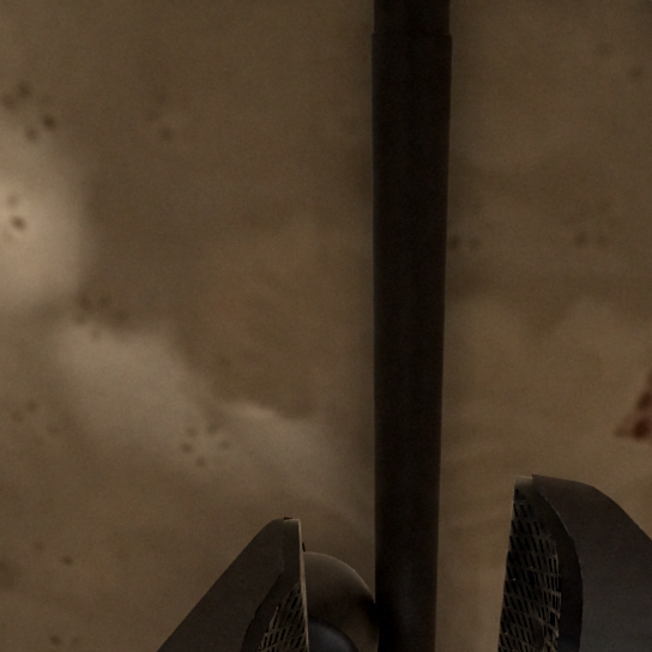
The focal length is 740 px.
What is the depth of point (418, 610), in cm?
15.9
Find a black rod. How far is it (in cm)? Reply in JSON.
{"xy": [422, 173], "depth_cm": 12.6}
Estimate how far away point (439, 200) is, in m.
0.129
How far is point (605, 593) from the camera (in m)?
0.084
